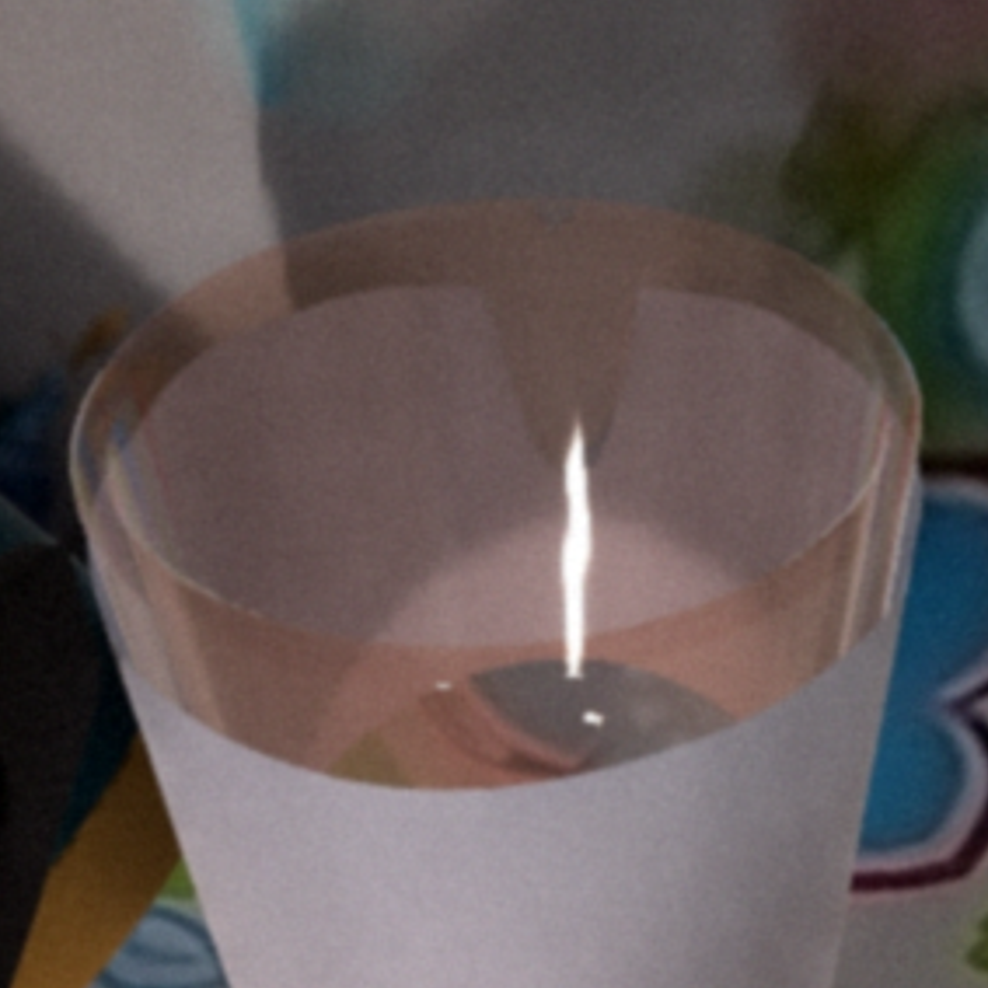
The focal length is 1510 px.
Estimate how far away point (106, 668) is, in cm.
15.7
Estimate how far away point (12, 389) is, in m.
0.171
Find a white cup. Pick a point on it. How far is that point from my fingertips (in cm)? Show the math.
Where the fingertips would meet: pixel (694, 642), depth ≈ 11.1 cm
White cup: pixel (658, 542), depth ≈ 17.2 cm
Forward = object depth − fingertip depth = 17.2 − 11.1 = 6.1 cm
Right of the fingertips ≈ -0.5 cm
Down from the fingertips ≈ -0.2 cm
Straight-line distance = √(forward² + right² + down²) = √(6.1² + (-0.5)² + (-0.2)²) = 6.1 cm
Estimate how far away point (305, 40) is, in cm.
14.7
